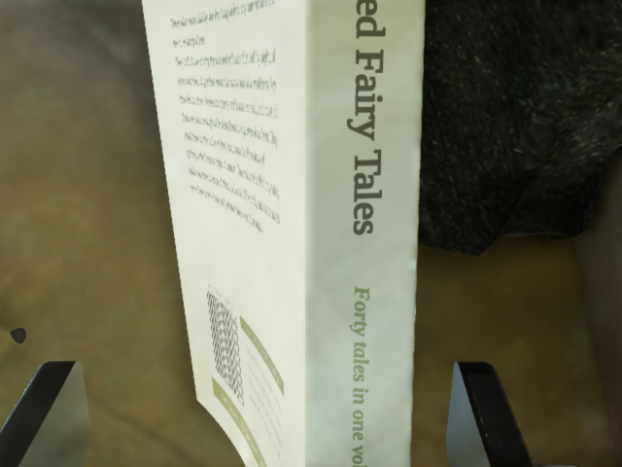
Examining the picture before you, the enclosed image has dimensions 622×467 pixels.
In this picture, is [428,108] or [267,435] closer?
[267,435]

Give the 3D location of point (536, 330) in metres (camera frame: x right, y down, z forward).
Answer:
(0.074, 0.032, 0.241)

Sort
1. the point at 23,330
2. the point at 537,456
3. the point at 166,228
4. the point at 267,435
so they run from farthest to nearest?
the point at 23,330, the point at 166,228, the point at 537,456, the point at 267,435

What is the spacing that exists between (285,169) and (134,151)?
0.521ft

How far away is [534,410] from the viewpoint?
238 millimetres

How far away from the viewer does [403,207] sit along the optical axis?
0.12 metres

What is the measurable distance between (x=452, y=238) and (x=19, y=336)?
0.18 metres

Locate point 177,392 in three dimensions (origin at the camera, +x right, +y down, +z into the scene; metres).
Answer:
(-0.050, 0.059, 0.273)

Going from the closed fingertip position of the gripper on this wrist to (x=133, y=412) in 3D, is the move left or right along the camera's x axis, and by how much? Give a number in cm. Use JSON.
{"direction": "left", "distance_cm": 5.9}

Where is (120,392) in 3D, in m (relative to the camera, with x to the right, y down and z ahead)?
(-0.072, 0.060, 0.279)

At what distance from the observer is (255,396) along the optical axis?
0.19 metres

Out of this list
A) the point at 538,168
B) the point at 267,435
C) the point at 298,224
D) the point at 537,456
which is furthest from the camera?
the point at 537,456

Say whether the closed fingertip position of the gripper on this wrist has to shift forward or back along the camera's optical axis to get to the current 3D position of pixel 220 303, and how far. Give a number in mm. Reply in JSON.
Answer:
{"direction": "forward", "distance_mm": 58}

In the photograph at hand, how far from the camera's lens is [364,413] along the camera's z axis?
0.431ft

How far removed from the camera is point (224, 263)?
0.20 meters

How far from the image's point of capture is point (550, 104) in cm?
17.9

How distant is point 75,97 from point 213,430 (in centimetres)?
13.8

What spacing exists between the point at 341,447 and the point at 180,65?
12.1cm

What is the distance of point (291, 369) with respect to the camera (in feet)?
0.47

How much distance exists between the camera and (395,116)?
121mm

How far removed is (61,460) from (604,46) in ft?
0.44

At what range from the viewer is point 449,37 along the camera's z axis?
195mm

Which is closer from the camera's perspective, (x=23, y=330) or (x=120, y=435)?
(x=120, y=435)

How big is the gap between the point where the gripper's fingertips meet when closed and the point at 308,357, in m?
0.03

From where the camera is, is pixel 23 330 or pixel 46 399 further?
pixel 23 330

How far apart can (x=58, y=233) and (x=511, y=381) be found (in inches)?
6.91

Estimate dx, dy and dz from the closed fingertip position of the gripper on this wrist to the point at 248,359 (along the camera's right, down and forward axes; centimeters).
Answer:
(-0.8, 0.2, 3.6)
